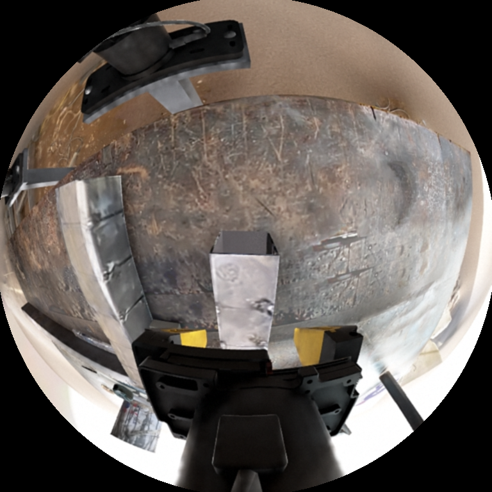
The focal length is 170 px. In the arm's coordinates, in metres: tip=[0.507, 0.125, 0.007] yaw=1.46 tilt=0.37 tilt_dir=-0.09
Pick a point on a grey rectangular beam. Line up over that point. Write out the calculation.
Grey rectangular beam: pixel (91, 357)
Where the gripper would land: (249, 307)
Offset right in the picture ≈ -0.321 m
Offset up in the picture ≈ -0.150 m
Picture right, in the arm's axes = (cos(yaw), sin(yaw)) = (cos(1.46), sin(1.46)) = (0.111, 0.994)
Picture up, in the arm's axes = (-sin(yaw), cos(yaw)) = (-0.994, 0.111)
Move = offset right * picture right + offset up * picture up = -0.321 * (0.111, 0.994) + (-0.150) * (-0.994, 0.111) = (0.113, -0.336) m
Target = tip + move = (0.507, 0.125) + (0.113, -0.336) = (0.620, -0.211) m
Length of the move = sqrt(0.113^2 + (-0.336)^2) = 0.354 m
Lined up already (within 0.02 m)? 0.354 >= 0.02, so no
